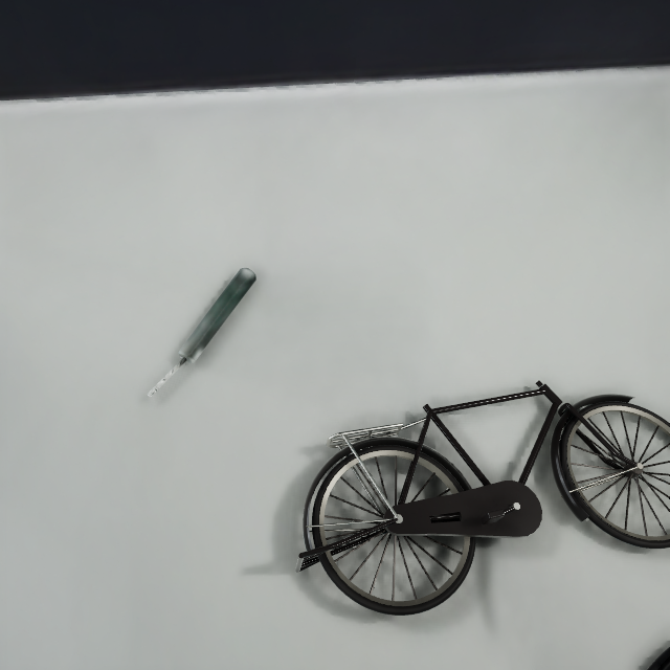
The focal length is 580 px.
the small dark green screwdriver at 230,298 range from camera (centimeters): 29
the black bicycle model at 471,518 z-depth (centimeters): 23
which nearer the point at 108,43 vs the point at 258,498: point at 258,498
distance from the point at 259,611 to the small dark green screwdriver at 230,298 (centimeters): 14
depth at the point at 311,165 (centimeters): 35
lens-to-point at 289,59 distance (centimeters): 36
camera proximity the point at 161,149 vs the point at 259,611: point at 259,611
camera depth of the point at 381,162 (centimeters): 35
